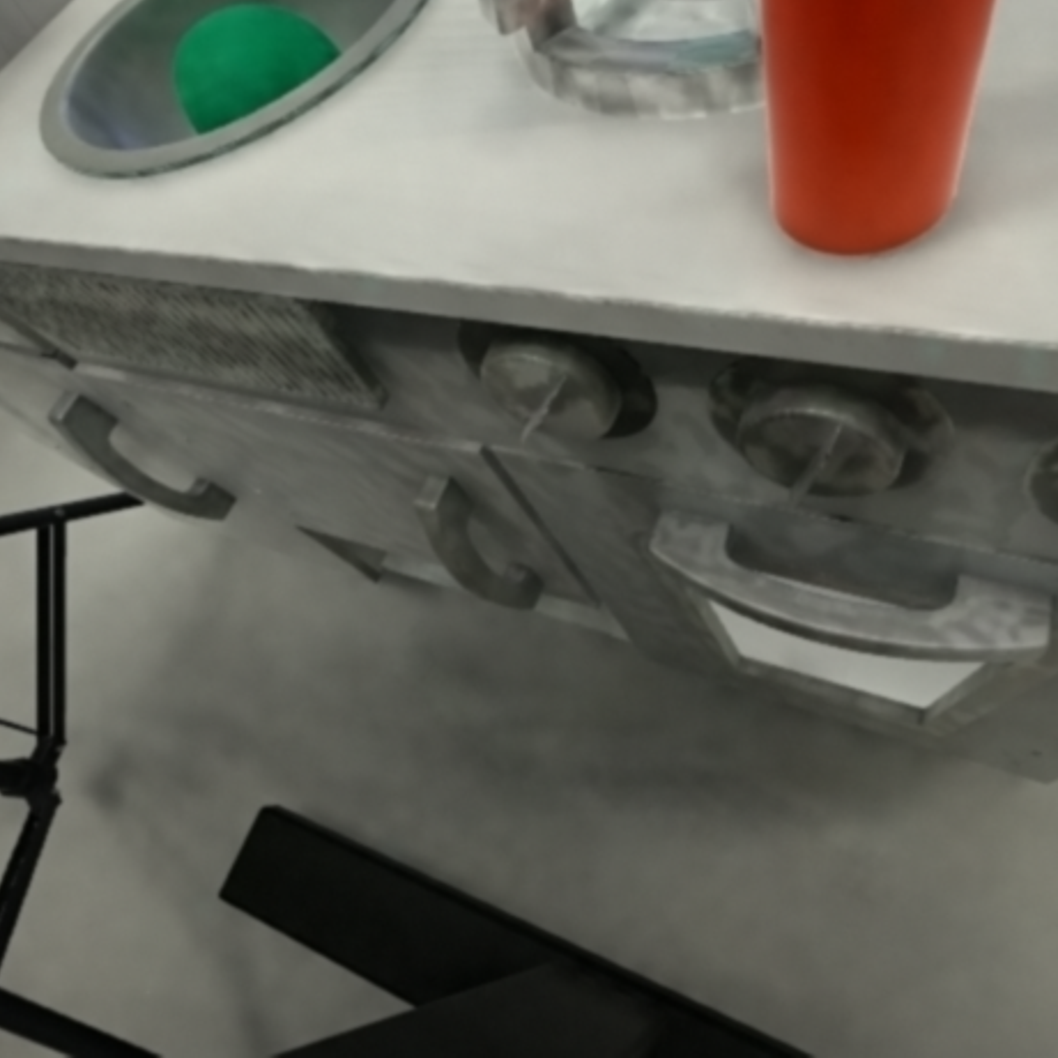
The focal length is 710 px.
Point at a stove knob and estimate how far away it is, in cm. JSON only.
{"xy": [817, 438], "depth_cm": 16.5}
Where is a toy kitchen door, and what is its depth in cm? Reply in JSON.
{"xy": [60, 422], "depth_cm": 38.1}
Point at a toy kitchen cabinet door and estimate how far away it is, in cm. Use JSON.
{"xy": [339, 470], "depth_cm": 34.3}
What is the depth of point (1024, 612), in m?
0.207
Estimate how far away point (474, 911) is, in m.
0.487
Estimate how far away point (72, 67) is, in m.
0.275
